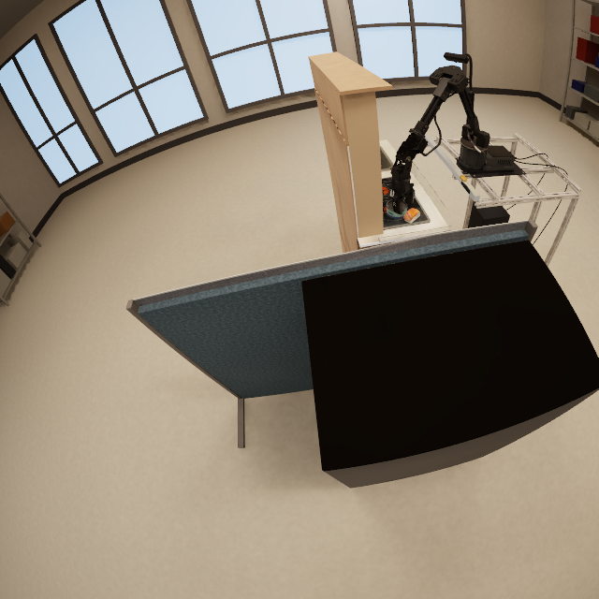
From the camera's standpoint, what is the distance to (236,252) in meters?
2.001

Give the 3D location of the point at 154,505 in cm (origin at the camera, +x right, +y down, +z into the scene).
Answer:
(-66.9, 95.4, 110.0)

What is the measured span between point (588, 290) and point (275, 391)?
6.093 ft

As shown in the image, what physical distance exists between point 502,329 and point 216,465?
1.226 metres

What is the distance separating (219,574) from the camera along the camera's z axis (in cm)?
88.3

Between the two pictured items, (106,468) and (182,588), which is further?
(106,468)

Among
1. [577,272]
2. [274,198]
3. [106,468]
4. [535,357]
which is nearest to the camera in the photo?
[535,357]

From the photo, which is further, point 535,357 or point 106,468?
point 106,468

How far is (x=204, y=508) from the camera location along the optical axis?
1.075m

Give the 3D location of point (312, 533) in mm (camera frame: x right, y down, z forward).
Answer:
(49, 903, 954)

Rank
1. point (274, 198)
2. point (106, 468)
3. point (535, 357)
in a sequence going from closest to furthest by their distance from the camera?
1. point (535, 357)
2. point (106, 468)
3. point (274, 198)

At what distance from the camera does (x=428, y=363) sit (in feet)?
1.558

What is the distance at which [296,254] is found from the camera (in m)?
1.870

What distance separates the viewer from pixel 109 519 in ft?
3.479

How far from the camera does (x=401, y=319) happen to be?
536mm

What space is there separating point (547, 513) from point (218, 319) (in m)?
1.450

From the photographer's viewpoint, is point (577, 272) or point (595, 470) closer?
point (595, 470)

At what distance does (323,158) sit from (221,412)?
222.7 cm

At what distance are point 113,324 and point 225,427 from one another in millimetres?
1162

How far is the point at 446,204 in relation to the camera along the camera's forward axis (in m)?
1.890

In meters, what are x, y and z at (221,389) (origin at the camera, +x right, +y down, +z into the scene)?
(-0.377, 0.436, 1.420)

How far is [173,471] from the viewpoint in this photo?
1.199 meters

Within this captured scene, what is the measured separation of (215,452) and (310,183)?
1.990 meters
